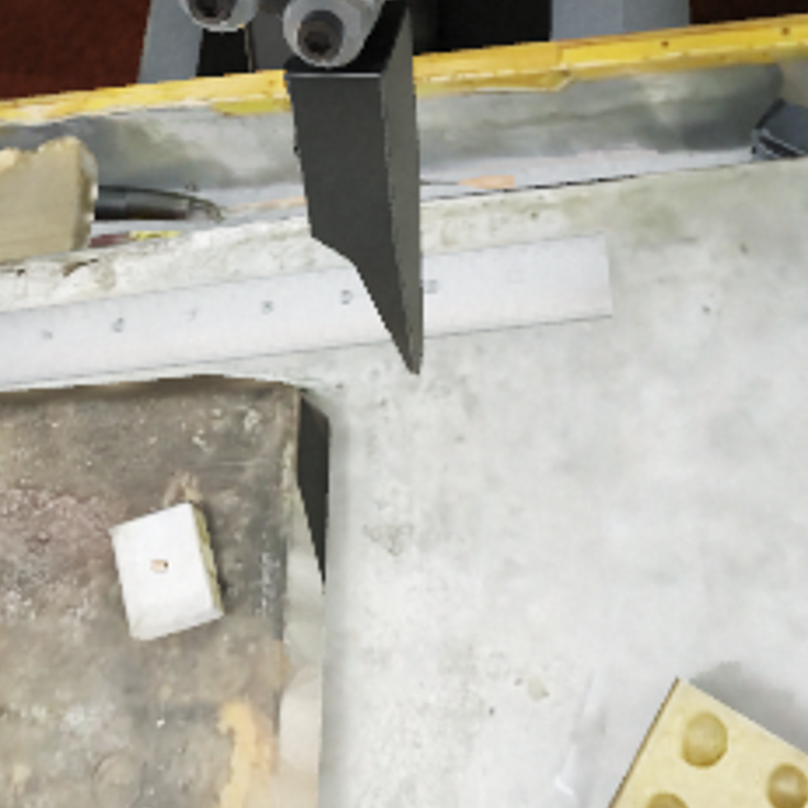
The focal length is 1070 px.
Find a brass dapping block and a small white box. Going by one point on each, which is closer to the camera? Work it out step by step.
Brass dapping block: pixel (676, 795), depth ≈ 22.3 cm
Small white box: pixel (145, 610), depth ≈ 26.9 cm
Comparison: 22.3 < 26.9
Closer to the camera: brass dapping block
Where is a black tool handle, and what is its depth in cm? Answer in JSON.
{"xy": [134, 201], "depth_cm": 61.7}
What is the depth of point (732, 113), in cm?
52.2
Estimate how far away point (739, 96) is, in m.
0.510
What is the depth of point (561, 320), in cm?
30.2
